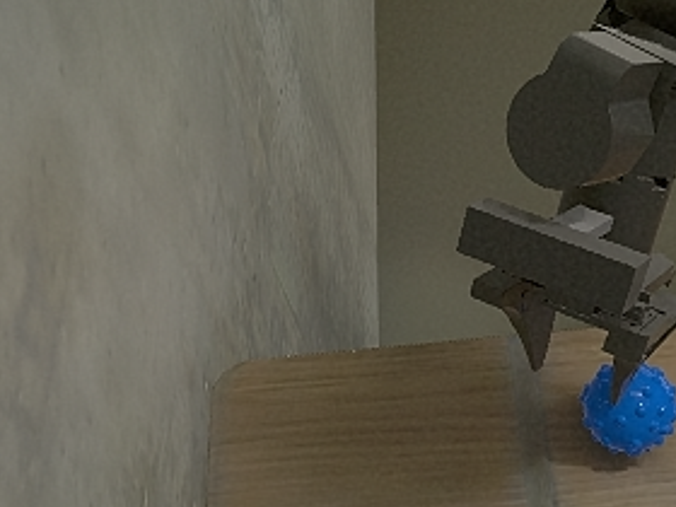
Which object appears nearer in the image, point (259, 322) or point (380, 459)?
point (380, 459)

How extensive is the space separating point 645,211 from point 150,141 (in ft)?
1.038

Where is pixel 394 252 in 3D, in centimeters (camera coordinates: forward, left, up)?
(190.3, -9.6, 0.2)

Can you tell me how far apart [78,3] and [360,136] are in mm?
1212

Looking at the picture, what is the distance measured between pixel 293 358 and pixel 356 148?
3.155 ft

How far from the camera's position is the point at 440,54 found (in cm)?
213.0

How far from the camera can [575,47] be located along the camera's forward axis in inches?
20.89

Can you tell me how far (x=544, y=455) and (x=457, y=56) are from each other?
1.463 meters

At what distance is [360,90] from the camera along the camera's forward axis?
6.165ft

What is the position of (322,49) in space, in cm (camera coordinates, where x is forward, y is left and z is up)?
(149.6, 2.0, 26.8)

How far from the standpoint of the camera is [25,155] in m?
0.538

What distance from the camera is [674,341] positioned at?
0.779 metres

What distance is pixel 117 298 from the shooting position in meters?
0.641

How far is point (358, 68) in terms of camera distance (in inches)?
73.71

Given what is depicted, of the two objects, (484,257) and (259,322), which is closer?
(484,257)

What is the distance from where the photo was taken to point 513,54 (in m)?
2.101
